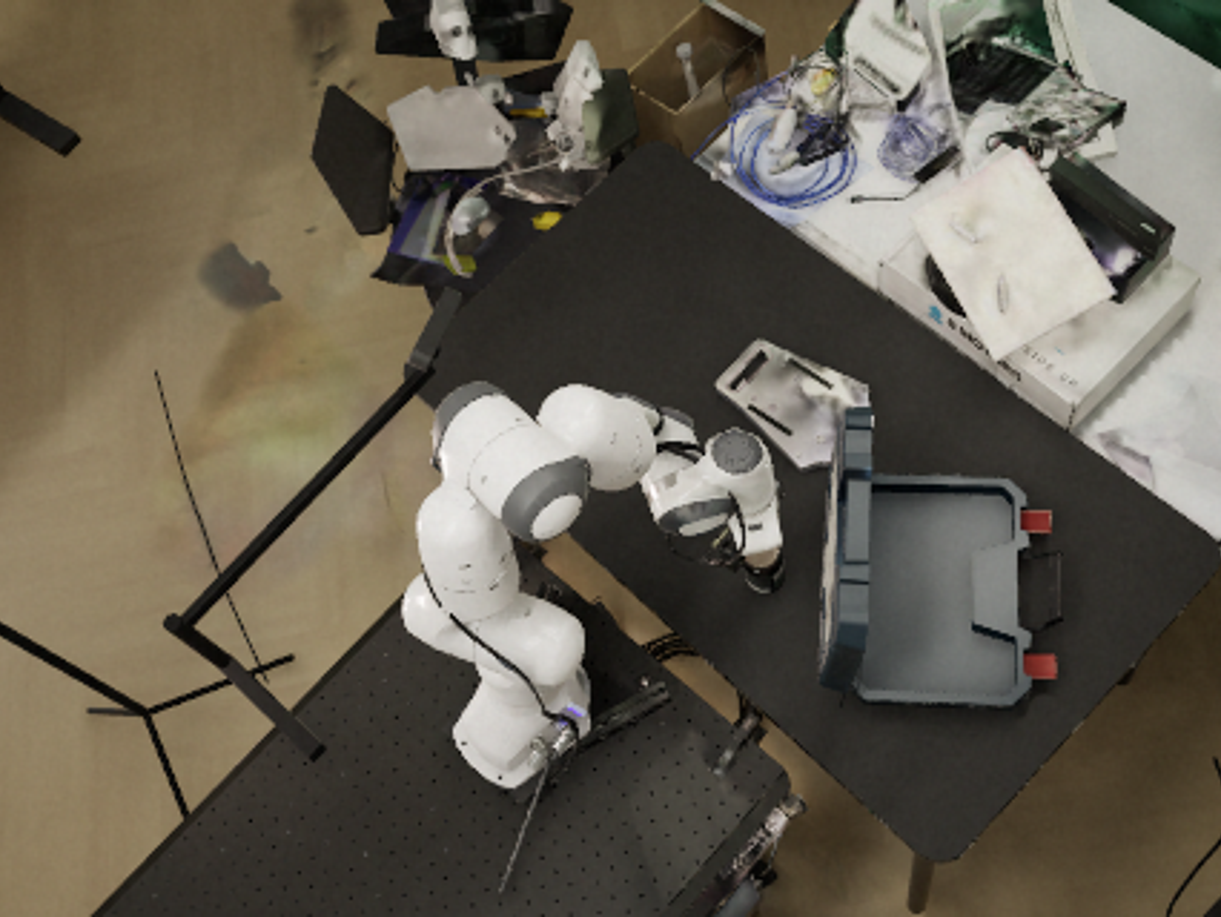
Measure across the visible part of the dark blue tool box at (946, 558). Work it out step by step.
True span ≈ 37.9 cm
Edges: (822, 556), (1059, 561)
Span in the image = √((1059 - 822)² + (561 - 556)²) = 237 px
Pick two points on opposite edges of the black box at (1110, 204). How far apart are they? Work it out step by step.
True span ≈ 23.0 cm
Edges: (1085, 158), (1149, 276)
Span in the image = √((1149 - 1085)² + (276 - 158)²) = 134 px
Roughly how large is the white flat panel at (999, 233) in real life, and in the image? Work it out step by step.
True span ≈ 30.4 cm
Edges: (965, 177), (1056, 329)
Span in the image = √((1056 - 965)² + (329 - 177)²) = 177 px
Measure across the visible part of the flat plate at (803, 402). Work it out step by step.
True span ≈ 16.2 cm
Edges: (762, 432), (825, 367)
Span in the image = √((825 - 762)² + (432 - 367)²) = 91 px
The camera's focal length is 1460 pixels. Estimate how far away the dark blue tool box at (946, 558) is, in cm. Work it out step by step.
Distance from the camera = focal length · true span / span in the image = 1460 · 37.9 / 237 = 233.5 cm
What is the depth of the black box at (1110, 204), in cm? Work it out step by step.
Distance from the camera = focal length · true span / span in the image = 1460 · 23.0 / 134 = 250.6 cm
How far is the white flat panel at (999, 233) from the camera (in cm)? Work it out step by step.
Distance from the camera = focal length · true span / span in the image = 1460 · 30.4 / 177 = 250.8 cm
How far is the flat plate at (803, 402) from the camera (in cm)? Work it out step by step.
Distance from the camera = focal length · true span / span in the image = 1460 · 16.2 / 91 = 259.9 cm
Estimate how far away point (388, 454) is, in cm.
347.9
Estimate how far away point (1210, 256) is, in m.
2.55
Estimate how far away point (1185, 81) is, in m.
2.70
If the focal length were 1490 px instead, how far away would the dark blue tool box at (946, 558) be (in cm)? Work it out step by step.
Distance from the camera = focal length · true span / span in the image = 1490 · 37.9 / 237 = 238.3 cm
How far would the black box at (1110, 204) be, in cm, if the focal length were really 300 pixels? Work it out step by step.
Distance from the camera = focal length · true span / span in the image = 300 · 23.0 / 134 = 51.5 cm
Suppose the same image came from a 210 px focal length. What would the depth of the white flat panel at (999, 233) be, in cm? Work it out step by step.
Distance from the camera = focal length · true span / span in the image = 210 · 30.4 / 177 = 36.1 cm
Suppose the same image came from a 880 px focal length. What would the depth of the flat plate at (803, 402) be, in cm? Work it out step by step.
Distance from the camera = focal length · true span / span in the image = 880 · 16.2 / 91 = 156.7 cm
